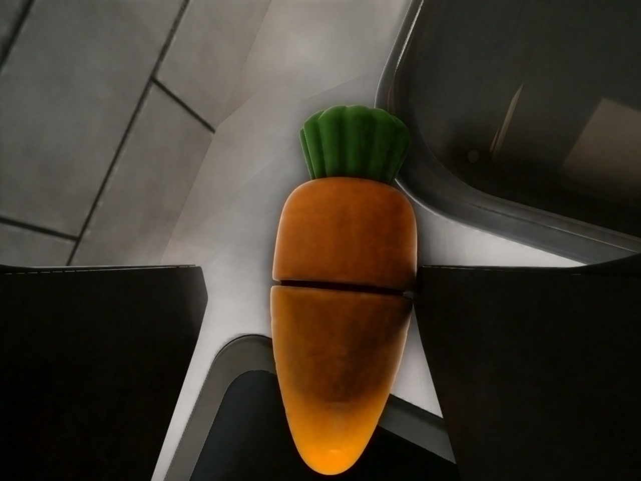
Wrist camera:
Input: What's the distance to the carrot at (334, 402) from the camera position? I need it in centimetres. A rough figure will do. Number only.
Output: 10
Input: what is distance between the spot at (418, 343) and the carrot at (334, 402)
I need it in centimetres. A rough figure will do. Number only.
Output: 4
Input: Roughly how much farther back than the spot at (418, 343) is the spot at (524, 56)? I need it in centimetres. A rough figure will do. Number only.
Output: 6
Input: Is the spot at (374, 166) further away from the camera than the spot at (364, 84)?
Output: No.
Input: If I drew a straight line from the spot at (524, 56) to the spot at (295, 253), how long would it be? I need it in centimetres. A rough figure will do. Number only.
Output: 15
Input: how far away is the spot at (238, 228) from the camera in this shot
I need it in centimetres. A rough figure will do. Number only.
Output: 15
